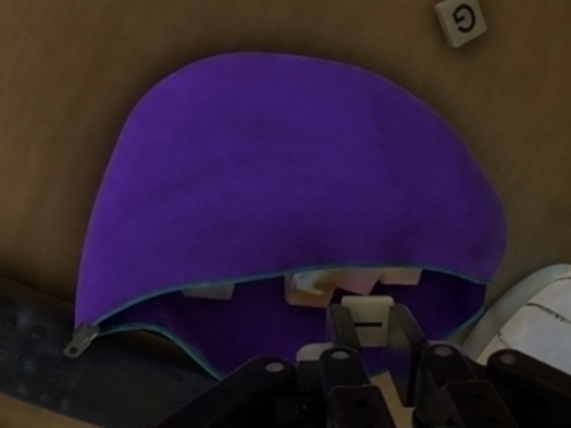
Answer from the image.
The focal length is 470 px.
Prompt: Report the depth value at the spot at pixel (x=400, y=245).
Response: About 14.6 cm.

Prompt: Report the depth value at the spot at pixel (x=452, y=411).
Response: About 9.3 cm.

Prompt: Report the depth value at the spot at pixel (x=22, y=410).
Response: About 17.8 cm.

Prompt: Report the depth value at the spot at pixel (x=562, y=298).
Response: About 19.1 cm.

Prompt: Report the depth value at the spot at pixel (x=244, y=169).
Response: About 13.0 cm.

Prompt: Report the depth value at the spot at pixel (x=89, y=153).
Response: About 14.9 cm.

